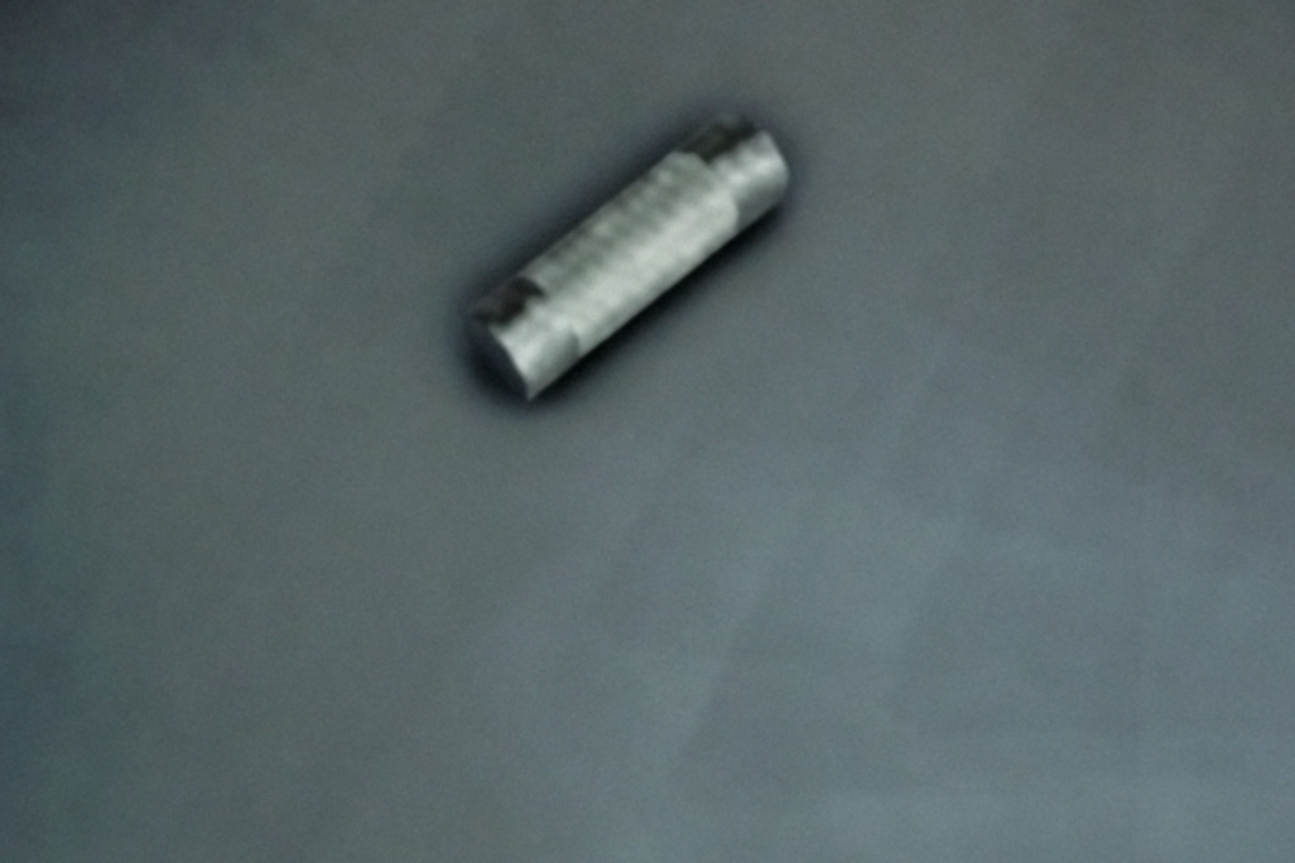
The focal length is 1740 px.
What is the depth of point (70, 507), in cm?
24.8
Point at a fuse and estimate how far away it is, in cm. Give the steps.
Position in the image: (661, 244)
Opposite edges: (483, 366), (769, 139)
Size in the image = sqrt((769 - 483)**2 + (366 - 139)**2) = 365 px
Real size ~ 5.2 cm
Depth = focal length * real size / size in the image = 1740 * 5.2 / 365 = 24.8 cm
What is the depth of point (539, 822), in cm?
23.1
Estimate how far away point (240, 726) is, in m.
0.237
